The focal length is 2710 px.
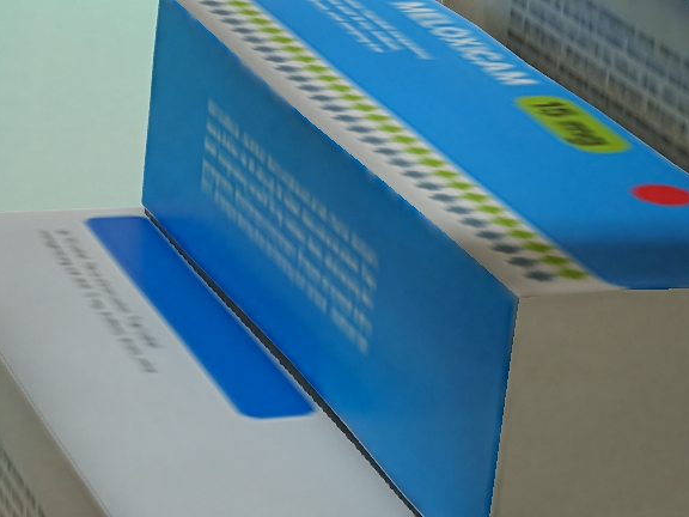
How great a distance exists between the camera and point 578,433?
32.4 cm

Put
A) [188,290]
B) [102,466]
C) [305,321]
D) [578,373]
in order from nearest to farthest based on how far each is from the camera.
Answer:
[578,373] < [102,466] < [305,321] < [188,290]

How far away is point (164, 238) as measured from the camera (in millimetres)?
425

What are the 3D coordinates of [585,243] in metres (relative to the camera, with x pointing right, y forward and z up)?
(0.030, 0.334, 0.002)

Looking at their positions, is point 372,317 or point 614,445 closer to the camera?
point 614,445

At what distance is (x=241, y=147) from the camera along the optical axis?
15.51 inches

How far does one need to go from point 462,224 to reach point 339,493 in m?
0.039

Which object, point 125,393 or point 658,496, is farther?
point 125,393

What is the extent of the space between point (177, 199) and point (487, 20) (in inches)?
2.24

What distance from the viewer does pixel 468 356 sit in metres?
0.327

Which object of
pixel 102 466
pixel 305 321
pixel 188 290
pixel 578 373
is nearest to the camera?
pixel 578 373

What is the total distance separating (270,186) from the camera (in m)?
0.384

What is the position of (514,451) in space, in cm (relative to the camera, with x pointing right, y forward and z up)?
(2.0, 32.1, -2.3)

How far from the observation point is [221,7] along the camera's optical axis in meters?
0.416

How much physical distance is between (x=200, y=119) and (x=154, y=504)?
88 millimetres

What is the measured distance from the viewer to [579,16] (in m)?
0.401

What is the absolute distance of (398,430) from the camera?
1.139 ft

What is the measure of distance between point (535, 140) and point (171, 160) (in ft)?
0.241

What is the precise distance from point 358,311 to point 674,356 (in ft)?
0.164

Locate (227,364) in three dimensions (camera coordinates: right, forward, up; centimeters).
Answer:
(-1.6, 38.1, -1.5)

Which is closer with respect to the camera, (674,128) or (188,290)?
(674,128)

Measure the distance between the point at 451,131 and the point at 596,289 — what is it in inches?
2.28

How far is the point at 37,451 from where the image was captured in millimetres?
360
